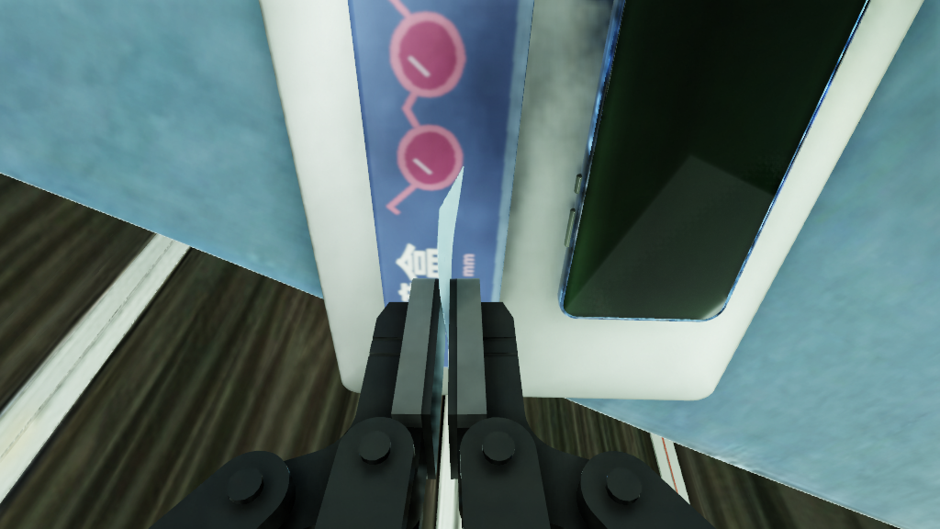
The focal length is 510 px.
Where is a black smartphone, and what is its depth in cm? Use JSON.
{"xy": [720, 68], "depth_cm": 16.3}
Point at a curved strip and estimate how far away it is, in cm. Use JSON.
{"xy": [444, 220], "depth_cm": 9.3}
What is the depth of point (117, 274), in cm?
62.1
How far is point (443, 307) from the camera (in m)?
0.102
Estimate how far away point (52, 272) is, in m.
0.556
